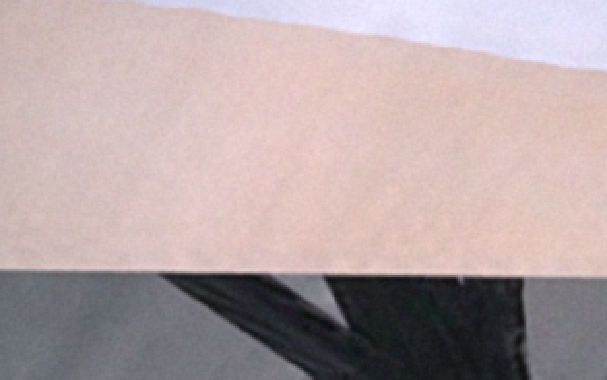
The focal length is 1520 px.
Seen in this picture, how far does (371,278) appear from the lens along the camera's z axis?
136.2 centimetres

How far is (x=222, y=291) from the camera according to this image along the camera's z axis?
4.270 feet

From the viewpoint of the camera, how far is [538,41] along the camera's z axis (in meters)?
0.370

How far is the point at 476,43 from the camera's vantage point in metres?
0.361

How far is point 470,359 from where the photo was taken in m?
1.306

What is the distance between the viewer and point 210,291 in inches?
51.05

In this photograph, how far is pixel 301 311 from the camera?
1.308m

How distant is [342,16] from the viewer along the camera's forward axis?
1.094ft
